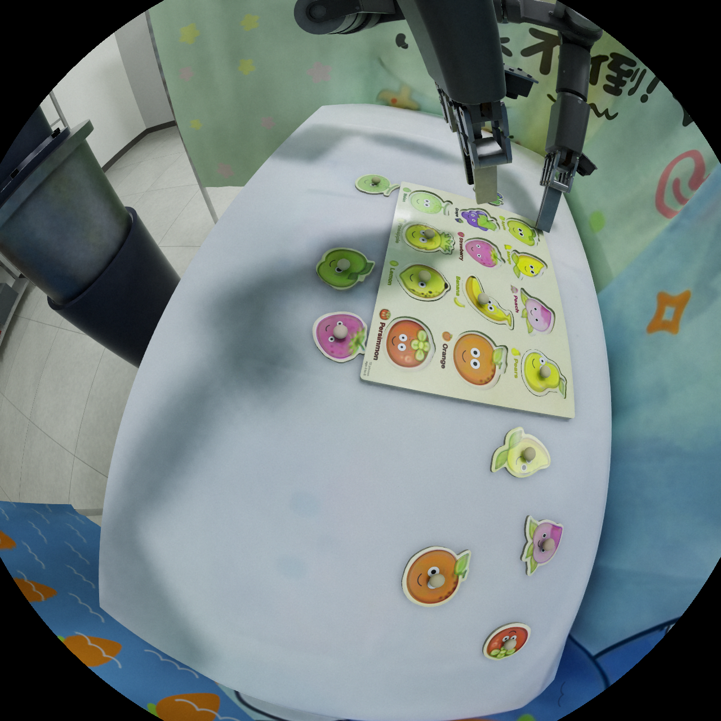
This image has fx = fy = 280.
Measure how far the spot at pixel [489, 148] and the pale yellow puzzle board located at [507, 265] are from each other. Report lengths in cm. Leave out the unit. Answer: 16.6
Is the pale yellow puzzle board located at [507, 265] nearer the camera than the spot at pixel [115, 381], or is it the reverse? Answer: pale yellow puzzle board located at [507, 265]
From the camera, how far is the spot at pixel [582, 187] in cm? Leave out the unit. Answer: 34.4
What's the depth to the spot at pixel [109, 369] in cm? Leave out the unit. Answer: 95.7
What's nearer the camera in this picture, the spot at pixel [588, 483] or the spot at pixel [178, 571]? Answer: spot at pixel [178, 571]
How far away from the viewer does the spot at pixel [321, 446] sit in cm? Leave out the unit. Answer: 21.7
